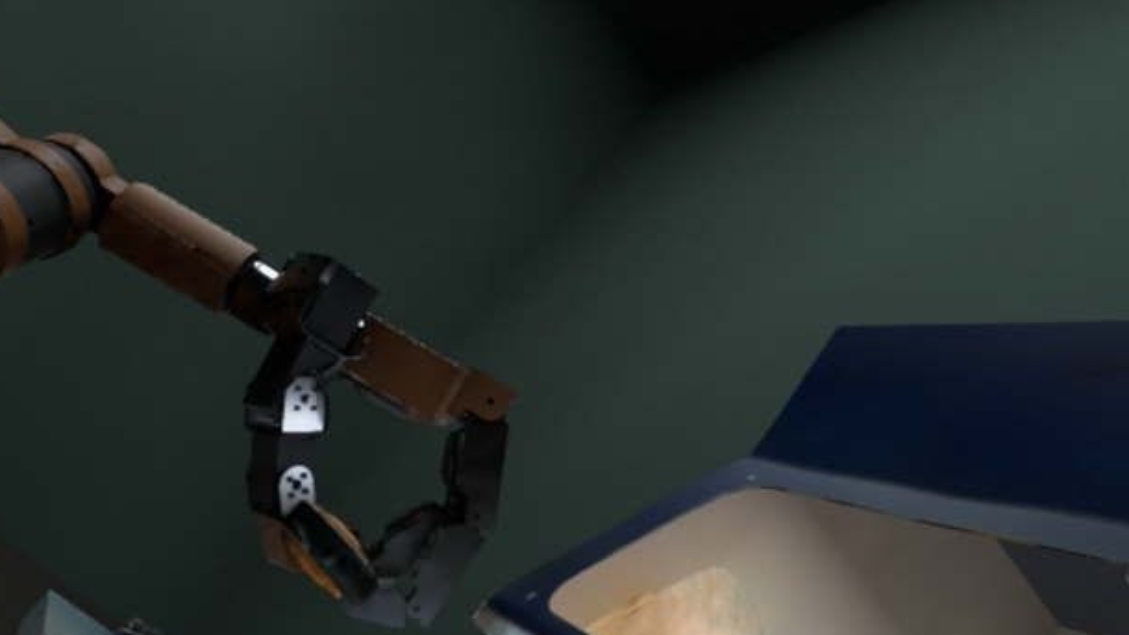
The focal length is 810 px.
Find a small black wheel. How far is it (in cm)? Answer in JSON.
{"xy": [343, 574], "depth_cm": 41.4}
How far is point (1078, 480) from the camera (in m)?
0.351
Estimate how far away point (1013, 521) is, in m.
0.351
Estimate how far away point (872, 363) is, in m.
0.490
